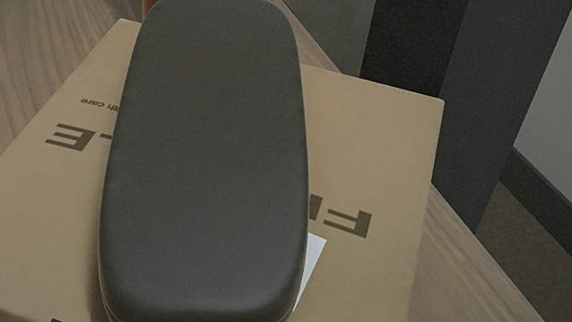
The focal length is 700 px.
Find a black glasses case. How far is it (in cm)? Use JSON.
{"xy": [218, 272], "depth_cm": 18.4}
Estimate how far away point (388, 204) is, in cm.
24.2
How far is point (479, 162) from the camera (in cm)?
85.3
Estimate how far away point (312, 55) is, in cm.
45.9
